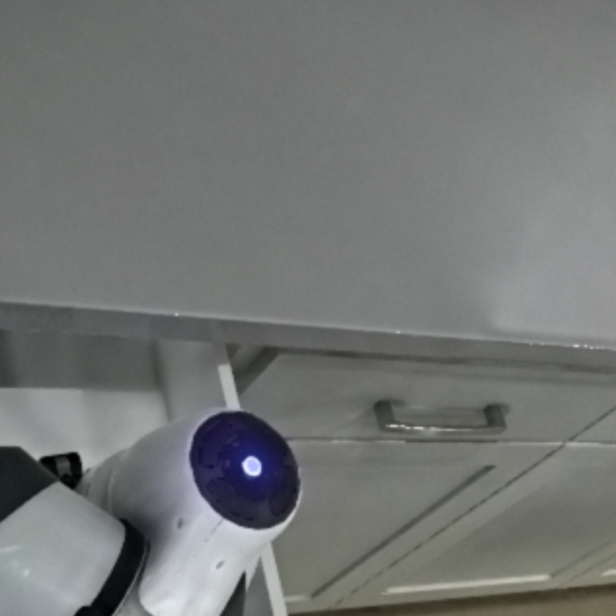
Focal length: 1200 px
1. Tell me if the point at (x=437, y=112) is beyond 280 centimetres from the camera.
no
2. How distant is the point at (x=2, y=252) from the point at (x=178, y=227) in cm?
Measured in 3D, the distance from the point at (x=178, y=227) to the point at (x=2, y=252) is 14 centimetres.
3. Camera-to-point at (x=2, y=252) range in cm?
The depth of the point at (x=2, y=252) is 87 centimetres.
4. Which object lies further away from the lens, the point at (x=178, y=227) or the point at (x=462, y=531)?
Between the point at (x=178, y=227) and the point at (x=462, y=531), the more distant from the lens is the point at (x=462, y=531).
